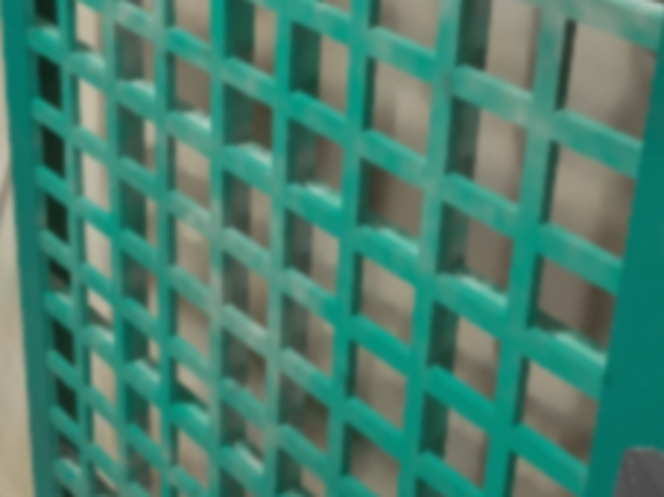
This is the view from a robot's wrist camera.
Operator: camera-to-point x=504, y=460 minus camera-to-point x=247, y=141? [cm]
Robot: Roughly -5 centimeters.
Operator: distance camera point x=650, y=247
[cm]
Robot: Roughly 21 centimeters.
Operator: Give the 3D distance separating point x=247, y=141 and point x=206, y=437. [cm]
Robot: Roughly 8 centimeters.
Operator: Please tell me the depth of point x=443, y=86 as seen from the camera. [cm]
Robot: Roughly 24 centimeters.
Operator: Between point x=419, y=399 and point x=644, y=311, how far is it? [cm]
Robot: Roughly 6 centimeters.
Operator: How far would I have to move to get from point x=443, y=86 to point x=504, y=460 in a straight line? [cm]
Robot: Roughly 7 centimeters.
